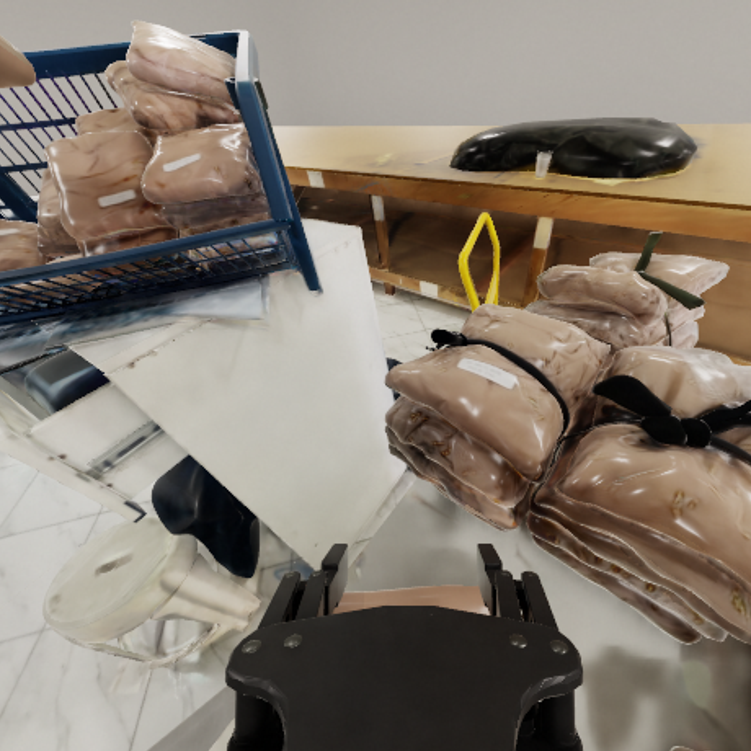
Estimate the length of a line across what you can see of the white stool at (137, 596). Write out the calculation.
True size ≈ 42.4 cm
Endpoints: (84, 543), (192, 651)
Size in the image = sqrt((192 - 84)^2 + (651 - 543)^2) = 153 px
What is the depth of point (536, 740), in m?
0.079
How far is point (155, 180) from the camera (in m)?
0.361
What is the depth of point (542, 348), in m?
0.252
